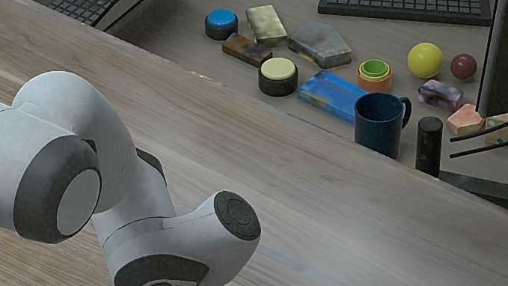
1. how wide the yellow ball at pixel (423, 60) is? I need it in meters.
about 0.06 m
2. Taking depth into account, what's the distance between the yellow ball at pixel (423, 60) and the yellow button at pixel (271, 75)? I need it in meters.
about 0.25 m
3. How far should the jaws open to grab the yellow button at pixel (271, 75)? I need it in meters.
about 0.07 m
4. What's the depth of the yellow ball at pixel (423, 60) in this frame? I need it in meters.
about 2.84 m
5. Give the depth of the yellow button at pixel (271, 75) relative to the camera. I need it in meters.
about 2.85 m
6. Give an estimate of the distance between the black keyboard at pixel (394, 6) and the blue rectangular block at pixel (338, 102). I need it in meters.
about 0.28 m
